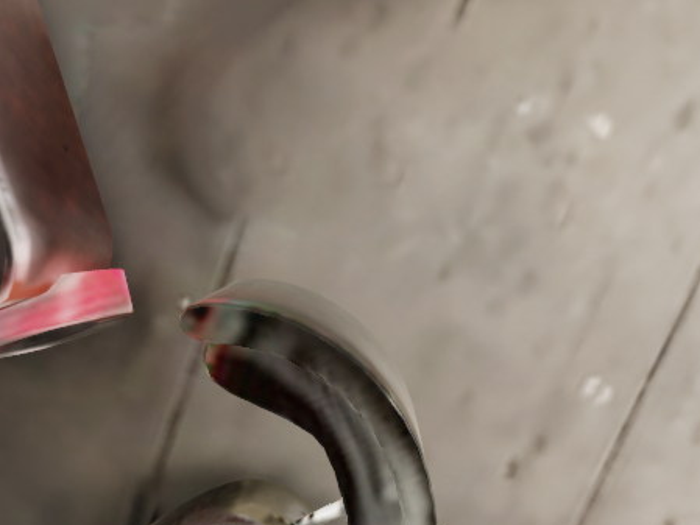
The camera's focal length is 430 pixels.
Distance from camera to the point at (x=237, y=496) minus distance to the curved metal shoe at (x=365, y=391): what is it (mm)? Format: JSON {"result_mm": 98}
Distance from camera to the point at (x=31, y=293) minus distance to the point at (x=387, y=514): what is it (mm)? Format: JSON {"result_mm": 56}
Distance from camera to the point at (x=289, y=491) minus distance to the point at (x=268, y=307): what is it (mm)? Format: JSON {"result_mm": 106}
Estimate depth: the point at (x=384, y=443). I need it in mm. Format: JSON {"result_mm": 73}
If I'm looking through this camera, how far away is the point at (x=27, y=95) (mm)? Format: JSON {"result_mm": 149}
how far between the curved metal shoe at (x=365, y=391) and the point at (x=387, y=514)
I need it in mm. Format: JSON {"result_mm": 32}
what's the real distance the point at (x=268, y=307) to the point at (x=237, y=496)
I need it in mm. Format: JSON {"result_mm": 132}
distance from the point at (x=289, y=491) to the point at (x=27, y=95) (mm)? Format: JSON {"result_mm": 177}
